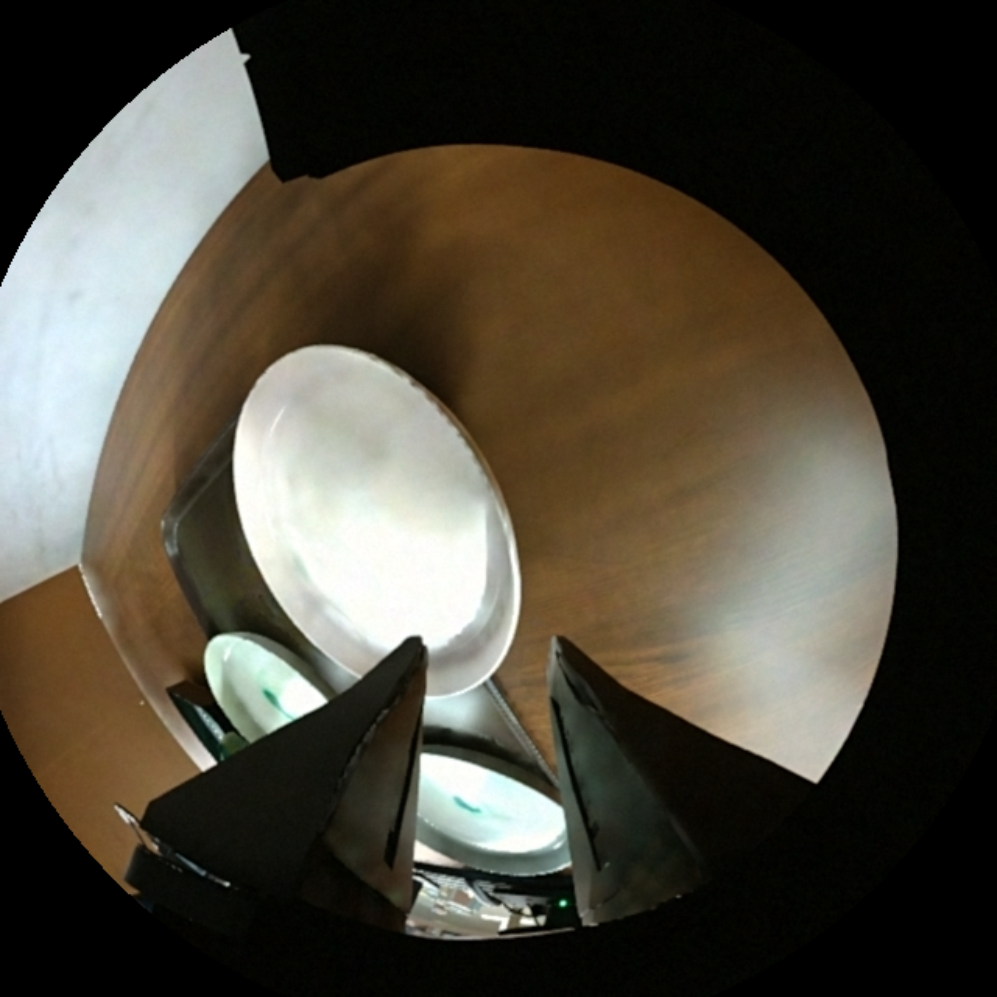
**Question:** Q: in the tool frame, how should the end effector translate to align with the white plate near (359, 463)? Reply in plain English.
**Answer:** Needs 6.2 centimetres left and 3.1 centimetres up to point at the white plate near (359, 463).

**Question:** Tell me whether the surface at (505, 169) is above or below the gripper axis in the wrist view, and how far. Tell me briefly.
**Answer:** 17.7 centimetres up in the wrist view.

**Question:** From the tips of the fingers, how far forward along the approach axis is the white plate near (359, 463)? Tell me briefly.
**Answer:** Still 8.7 centimetres.

**Question:** right of the claw: the surface at (720, 605)?
**Answer:** yep

**Question:** How deep is the surface at (505, 169) relative to the fingertips, in the gripper's pointing direction? Tell me briefly.
**Answer:** About 10.2 centimetres.

**Question:** What direction, left or right, puts the gripper in line with the surface at (293, 232)? Tell me briefly.
**Answer:** Left!

